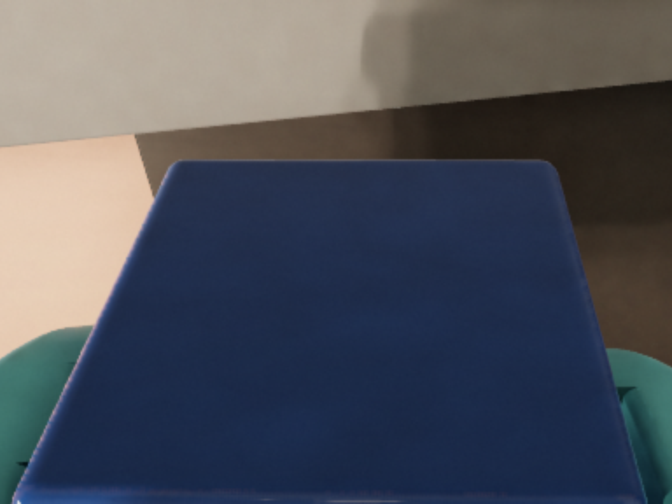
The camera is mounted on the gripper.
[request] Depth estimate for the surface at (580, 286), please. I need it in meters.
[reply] 0.061 m.
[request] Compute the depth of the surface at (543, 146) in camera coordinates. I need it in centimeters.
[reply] 11.0 cm.
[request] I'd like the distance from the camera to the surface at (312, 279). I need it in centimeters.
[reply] 6.3 cm.
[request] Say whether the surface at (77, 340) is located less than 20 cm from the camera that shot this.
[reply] Yes.
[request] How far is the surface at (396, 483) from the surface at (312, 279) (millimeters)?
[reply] 18 mm.
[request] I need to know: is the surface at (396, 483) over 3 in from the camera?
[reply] No.
